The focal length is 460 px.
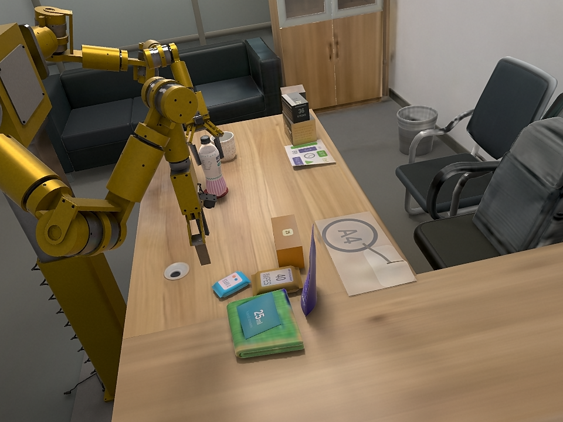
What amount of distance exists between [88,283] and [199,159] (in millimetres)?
554

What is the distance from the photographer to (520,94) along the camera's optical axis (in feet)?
6.765

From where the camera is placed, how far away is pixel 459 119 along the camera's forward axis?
238.2 cm

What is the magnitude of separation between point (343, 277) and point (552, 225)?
787mm

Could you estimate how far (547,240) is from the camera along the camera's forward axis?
1542 mm

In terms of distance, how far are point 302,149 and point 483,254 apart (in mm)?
789

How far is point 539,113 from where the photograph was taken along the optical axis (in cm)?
194.9

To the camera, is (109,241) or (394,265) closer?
(109,241)

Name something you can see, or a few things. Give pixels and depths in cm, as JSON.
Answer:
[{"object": "long orange box", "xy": [292, 246], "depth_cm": 122.8}, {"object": "teal flat sachet", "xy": [251, 321], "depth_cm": 108.7}, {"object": "visitor chair", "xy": [504, 107], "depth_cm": 215.0}, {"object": "flat rectangular sheet", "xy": [360, 258], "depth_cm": 127.2}, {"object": "backpack", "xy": [556, 150], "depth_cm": 148.7}, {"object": "drink bottle", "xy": [208, 168], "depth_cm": 151.6}]

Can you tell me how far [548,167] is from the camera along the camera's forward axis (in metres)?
1.518

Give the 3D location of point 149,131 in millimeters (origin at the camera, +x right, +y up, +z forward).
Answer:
(-227, 137, 797)

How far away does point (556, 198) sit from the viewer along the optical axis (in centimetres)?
148.9

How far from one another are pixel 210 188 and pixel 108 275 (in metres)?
0.501

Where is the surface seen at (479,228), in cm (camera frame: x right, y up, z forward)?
(77.6, -7.0, 182.0)

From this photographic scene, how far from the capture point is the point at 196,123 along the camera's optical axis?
4.971ft

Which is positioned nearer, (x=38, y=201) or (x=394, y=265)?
(x=38, y=201)

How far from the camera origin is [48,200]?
78.3cm

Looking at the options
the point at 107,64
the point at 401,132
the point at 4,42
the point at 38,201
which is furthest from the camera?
the point at 401,132
